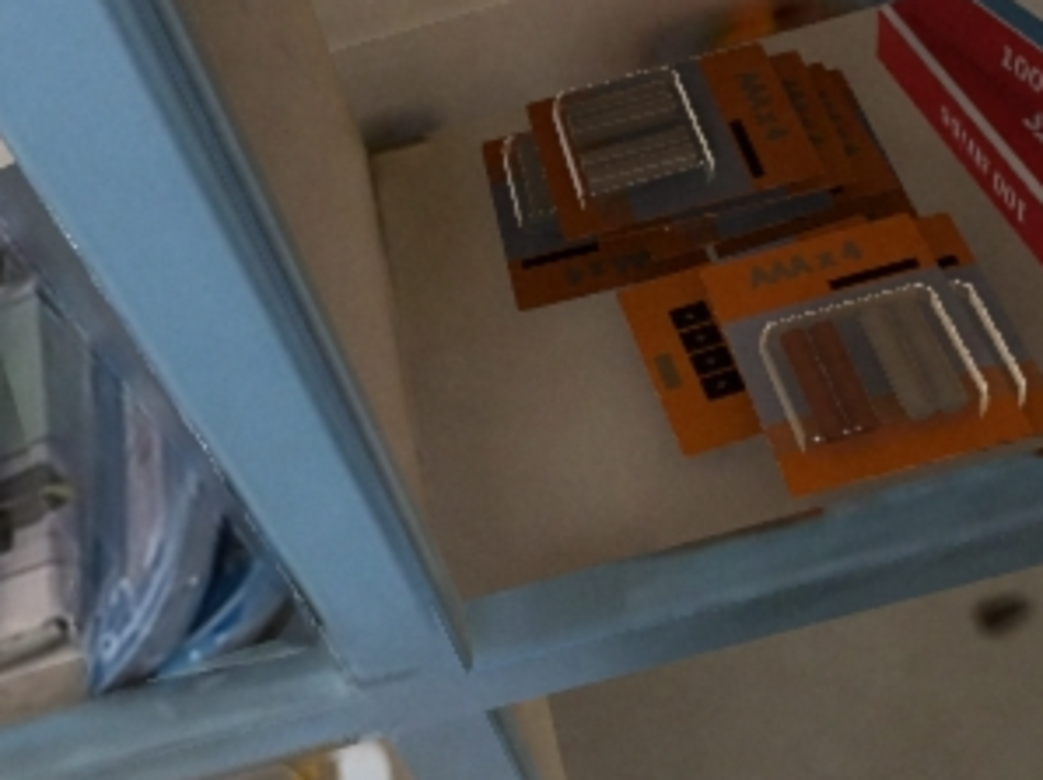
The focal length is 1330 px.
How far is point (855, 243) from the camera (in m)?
0.502
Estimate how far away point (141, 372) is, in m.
0.485
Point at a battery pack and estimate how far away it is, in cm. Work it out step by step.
Location: (638, 134)
Endpoints: (546, 172), (790, 107)
Apparent span = √((790 - 546)² + (172 - 107)²) = 253 px
True span ≈ 10.2 cm
Depth = focal length × true span / apparent span = 1330 × 10.2 / 253 = 53.6 cm
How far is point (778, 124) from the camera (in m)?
0.534
